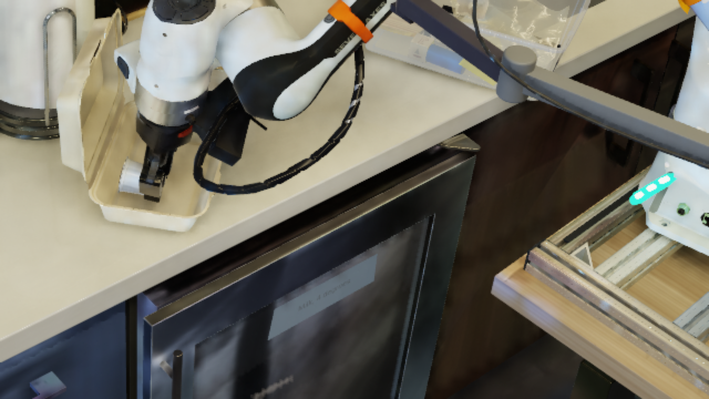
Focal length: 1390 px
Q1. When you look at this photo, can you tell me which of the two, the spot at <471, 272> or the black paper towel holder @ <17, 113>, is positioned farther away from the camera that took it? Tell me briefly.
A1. The spot at <471, 272>, it's more distant.

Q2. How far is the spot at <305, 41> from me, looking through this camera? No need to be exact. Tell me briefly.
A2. 158 cm or so.

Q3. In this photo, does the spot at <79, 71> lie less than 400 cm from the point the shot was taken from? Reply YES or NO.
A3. YES

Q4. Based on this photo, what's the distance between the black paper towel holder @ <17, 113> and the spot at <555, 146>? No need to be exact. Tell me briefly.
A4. Somewhere around 93 cm.

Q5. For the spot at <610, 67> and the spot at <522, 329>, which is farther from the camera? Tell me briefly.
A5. The spot at <522, 329>, I'd say.

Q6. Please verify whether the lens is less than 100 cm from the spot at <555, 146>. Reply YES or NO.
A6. NO

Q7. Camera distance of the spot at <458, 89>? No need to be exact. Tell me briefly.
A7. Its depth is about 212 cm.

